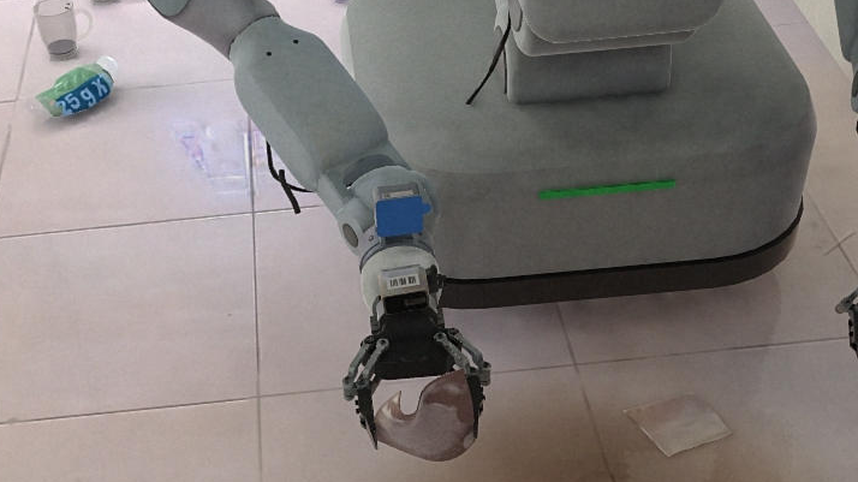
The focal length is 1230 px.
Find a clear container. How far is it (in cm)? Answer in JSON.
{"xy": [61, 16], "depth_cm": 215.0}
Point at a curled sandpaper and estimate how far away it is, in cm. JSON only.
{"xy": [418, 438], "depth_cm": 103.3}
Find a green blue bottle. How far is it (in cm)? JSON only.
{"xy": [66, 99], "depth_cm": 204.8}
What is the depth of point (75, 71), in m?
2.097
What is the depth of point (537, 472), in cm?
141.8
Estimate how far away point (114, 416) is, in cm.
153.4
